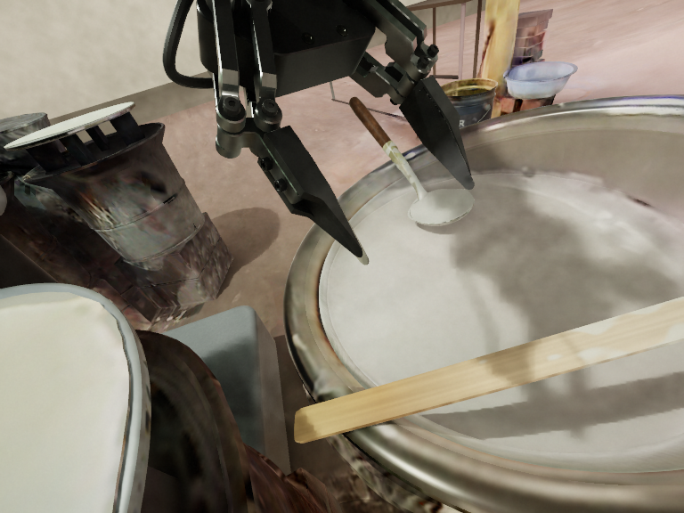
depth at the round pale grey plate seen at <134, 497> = 0.11 meters.
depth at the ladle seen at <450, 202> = 0.46 meters.
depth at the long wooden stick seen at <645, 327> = 0.19 meters.
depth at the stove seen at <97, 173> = 0.94 meters.
